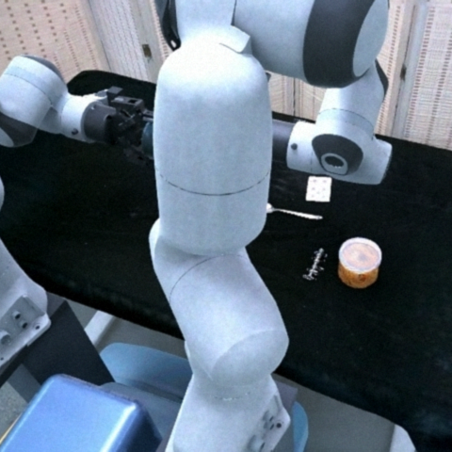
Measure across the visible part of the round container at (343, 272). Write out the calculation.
Physical size ~ 7.9 cm
Opposite edges: (338, 272), (376, 277)
Size in pixels = sqrt((376 - 338)**2 + (277 - 272)**2) = 38 px
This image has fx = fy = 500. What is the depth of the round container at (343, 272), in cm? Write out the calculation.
Distance from the camera = focal length * physical size / size in pixels = 500 * 7.9 / 38 = 103.9 cm
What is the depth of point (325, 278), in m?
1.054
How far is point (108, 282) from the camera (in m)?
1.056
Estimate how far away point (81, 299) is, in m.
1.094
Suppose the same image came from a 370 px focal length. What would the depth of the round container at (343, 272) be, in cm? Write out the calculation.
Distance from the camera = focal length * physical size / size in pixels = 370 * 7.9 / 38 = 76.9 cm
